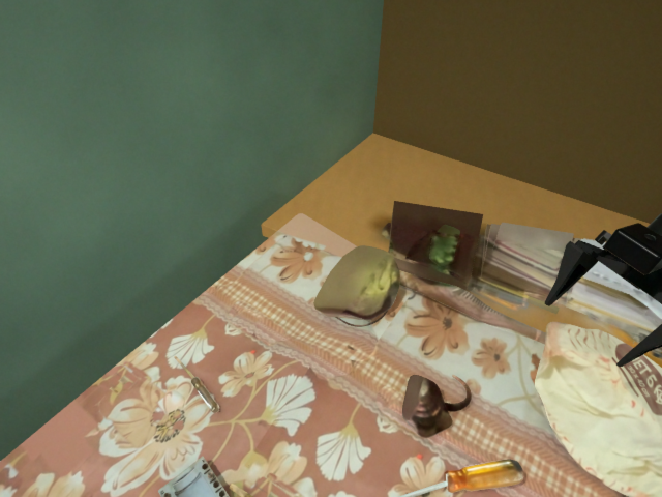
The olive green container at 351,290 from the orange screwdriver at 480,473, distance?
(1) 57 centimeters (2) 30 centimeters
2
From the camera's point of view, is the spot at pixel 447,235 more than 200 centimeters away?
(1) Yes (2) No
2
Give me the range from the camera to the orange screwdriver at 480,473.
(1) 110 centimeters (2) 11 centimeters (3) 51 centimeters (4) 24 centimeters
3
